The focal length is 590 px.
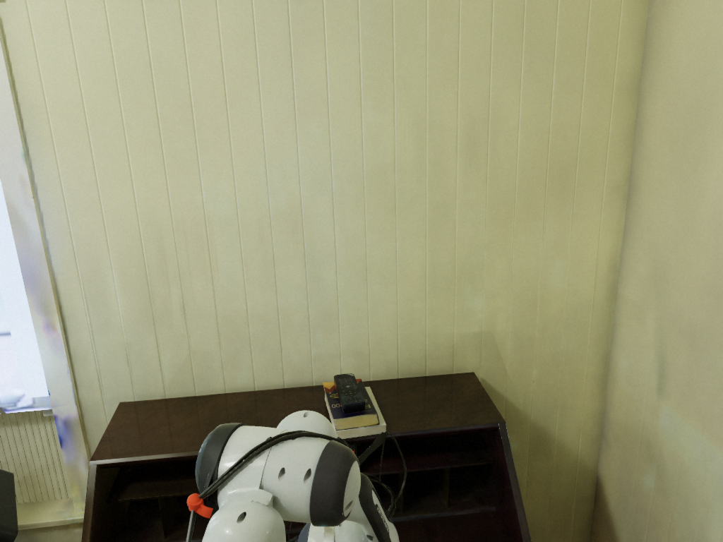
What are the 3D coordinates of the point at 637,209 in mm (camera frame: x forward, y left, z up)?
(1594, -752, 166)

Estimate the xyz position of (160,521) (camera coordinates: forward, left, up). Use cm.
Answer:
(152.2, 52.2, -65.0)

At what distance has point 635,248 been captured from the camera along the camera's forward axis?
162.0 centimetres

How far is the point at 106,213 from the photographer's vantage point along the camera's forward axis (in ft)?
4.848

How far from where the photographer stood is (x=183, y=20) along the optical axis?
1.366 m

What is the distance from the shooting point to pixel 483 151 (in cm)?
154.9

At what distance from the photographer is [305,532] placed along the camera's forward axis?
105.9 cm

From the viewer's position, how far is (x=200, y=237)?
60.06 inches

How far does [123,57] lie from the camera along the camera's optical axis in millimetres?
1374

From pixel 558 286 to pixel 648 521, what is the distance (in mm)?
702

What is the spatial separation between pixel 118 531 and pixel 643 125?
171.3 centimetres

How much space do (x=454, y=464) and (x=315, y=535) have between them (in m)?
0.558

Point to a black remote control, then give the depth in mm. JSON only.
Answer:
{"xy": [344, 388], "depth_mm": 1491}

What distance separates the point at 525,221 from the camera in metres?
1.625

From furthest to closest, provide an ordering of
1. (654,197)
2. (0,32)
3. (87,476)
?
1. (87,476)
2. (654,197)
3. (0,32)

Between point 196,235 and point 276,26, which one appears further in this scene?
point 196,235

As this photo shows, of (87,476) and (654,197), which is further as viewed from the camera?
(87,476)

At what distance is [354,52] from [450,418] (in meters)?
0.946
